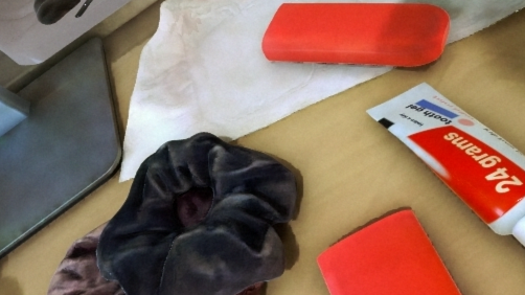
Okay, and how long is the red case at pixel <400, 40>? 10.7 cm
